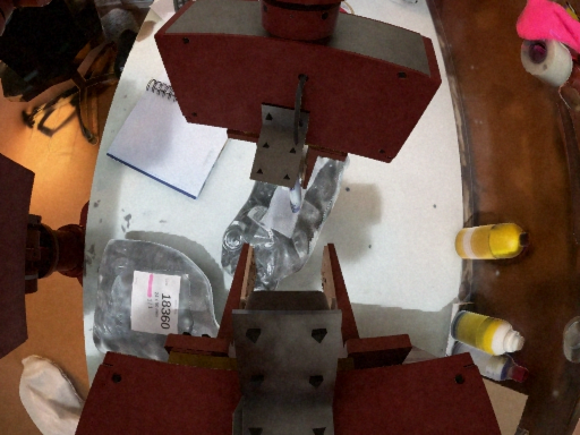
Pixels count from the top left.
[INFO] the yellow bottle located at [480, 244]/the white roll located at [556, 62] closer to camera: white roll
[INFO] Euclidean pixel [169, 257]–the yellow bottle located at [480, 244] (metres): 0.563
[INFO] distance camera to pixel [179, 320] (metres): 0.354
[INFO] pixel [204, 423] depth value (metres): 0.066
